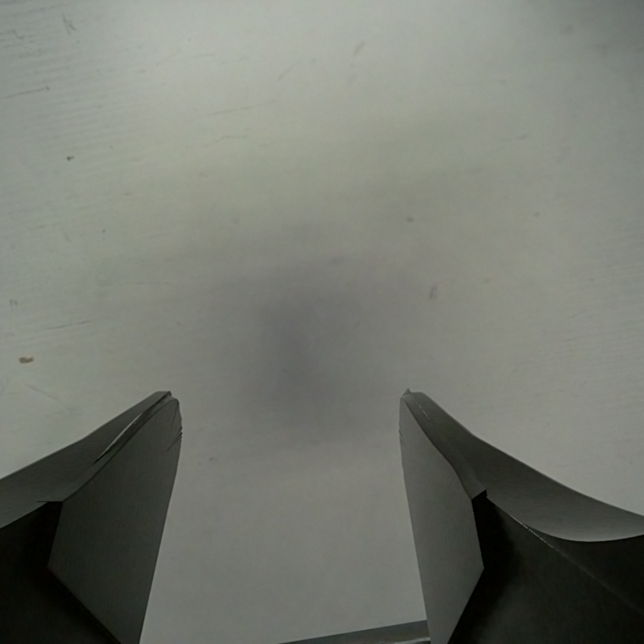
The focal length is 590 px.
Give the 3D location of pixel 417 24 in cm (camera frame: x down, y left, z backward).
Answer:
(-12.3, -4.0, -24.2)

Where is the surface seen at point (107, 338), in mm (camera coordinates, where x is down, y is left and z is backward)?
(8, 105, -286)

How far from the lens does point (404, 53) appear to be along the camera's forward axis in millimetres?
245

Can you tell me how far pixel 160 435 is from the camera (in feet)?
0.423

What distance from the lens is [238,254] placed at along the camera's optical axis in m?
0.273

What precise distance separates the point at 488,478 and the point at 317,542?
26.6 cm

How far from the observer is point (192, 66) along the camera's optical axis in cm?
24.5

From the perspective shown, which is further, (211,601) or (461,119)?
(211,601)

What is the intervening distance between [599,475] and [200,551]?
226mm

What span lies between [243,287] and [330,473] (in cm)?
11.3

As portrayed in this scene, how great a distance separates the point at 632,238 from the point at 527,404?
95mm

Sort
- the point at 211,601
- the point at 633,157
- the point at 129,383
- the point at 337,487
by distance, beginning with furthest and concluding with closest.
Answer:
1. the point at 211,601
2. the point at 337,487
3. the point at 129,383
4. the point at 633,157

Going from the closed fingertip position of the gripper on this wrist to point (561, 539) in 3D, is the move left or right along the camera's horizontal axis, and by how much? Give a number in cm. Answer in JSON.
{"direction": "right", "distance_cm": 3.4}

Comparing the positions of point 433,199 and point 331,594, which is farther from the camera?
point 331,594

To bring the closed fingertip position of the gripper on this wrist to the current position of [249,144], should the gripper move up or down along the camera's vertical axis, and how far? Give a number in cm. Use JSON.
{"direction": "up", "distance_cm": 9.4}

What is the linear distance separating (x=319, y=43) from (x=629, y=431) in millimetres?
249

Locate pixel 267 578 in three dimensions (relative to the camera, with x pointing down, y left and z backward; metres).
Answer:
(0.149, 0.032, -0.340)

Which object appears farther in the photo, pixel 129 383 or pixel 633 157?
pixel 129 383

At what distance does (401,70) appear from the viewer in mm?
247

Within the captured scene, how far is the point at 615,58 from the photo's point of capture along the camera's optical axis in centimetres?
24.8

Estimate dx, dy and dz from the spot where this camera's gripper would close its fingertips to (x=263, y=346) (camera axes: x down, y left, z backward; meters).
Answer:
(-0.005, 0.019, -0.149)

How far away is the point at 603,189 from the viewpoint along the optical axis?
10.51 inches

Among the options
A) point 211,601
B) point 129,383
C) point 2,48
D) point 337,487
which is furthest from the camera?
point 211,601

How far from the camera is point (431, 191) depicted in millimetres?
265

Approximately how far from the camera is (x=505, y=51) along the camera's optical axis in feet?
0.807

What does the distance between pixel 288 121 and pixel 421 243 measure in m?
0.081

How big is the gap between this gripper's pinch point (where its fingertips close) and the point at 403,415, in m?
0.029
